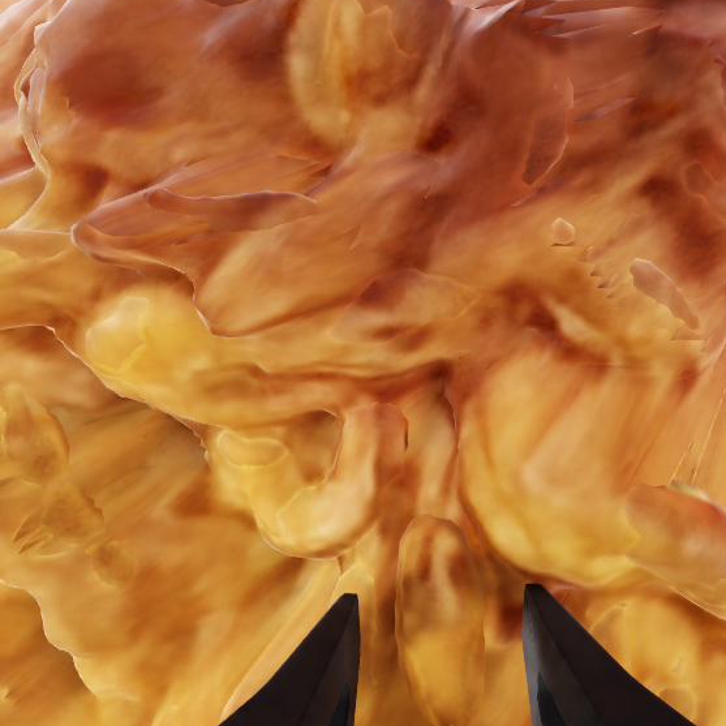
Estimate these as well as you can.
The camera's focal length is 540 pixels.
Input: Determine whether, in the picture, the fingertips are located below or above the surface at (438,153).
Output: below
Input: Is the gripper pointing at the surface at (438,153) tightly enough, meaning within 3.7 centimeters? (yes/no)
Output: no
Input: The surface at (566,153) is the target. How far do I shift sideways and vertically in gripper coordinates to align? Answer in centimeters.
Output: 2.7 centimeters to the right, 8.6 centimeters up
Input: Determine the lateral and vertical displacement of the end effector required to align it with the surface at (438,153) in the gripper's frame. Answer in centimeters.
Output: 0.1 centimeters to the left, 8.6 centimeters up
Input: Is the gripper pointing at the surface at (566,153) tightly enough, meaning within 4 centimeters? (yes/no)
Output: no
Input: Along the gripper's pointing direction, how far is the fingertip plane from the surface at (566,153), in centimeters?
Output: about 4.4 centimeters
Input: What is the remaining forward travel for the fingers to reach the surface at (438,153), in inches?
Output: about 1.7 inches
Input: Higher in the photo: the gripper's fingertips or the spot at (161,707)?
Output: the gripper's fingertips
